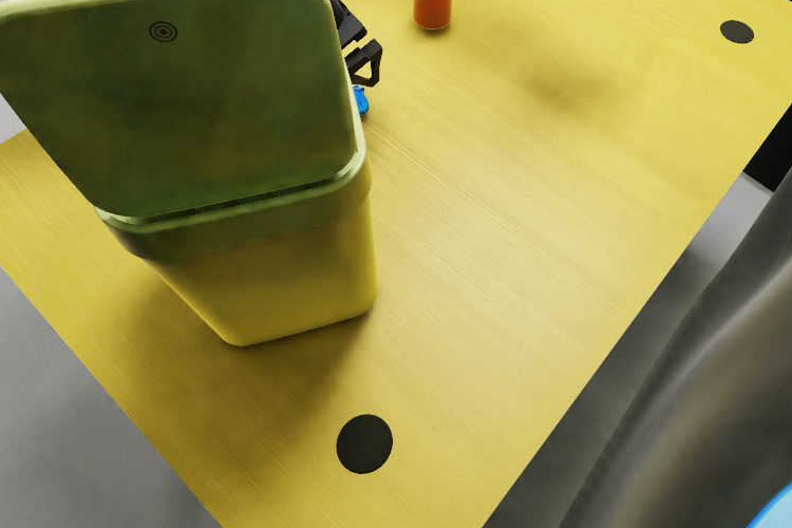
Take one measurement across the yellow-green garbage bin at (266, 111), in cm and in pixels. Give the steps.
Physical size ≈ 19.8 cm
Edges: (73, 185), (359, 117)
Size in pixels = √((359 - 73)² + (185 - 117)²) = 294 px
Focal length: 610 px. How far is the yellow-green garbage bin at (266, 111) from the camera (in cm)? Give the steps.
Distance from the camera = focal length × physical size / size in pixels = 610 × 19.8 / 294 = 41.1 cm
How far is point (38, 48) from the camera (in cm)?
33.1
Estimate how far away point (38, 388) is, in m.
1.356
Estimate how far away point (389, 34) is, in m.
0.994
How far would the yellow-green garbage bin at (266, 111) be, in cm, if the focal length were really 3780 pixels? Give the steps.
Distance from the camera = focal length × physical size / size in pixels = 3780 × 19.8 / 294 = 254.6 cm
